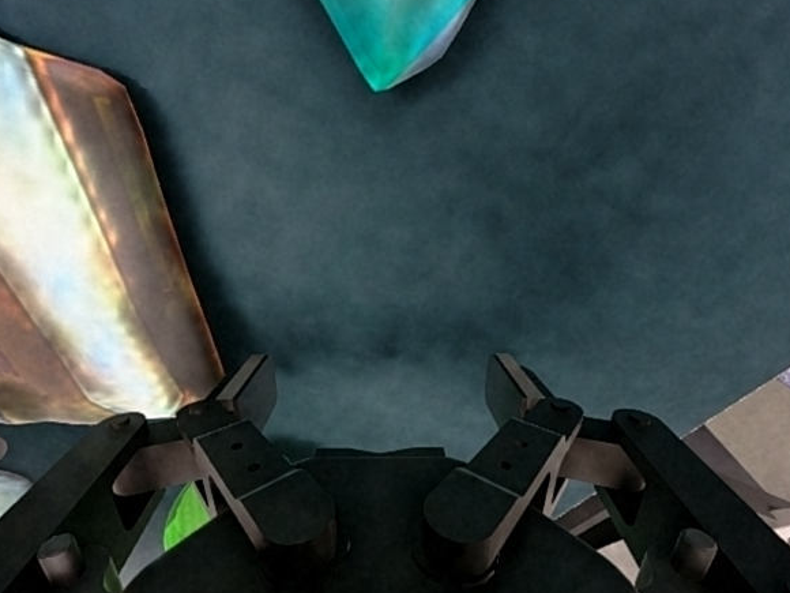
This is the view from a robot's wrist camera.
For a straight-on approach to point x=706, y=382, what lateral and vertical repositioning does the gripper need first? Round it. -> 6 inches to the right, 1 inch down
Hey, is point x=451, y=383 within 3.1 inches of your fingertips right now? -> yes
point x=775, y=316 less than 2.7 inches from the end effector fingertips -> no
i need the depth for point x=706, y=382
Round it. -> around 7 inches
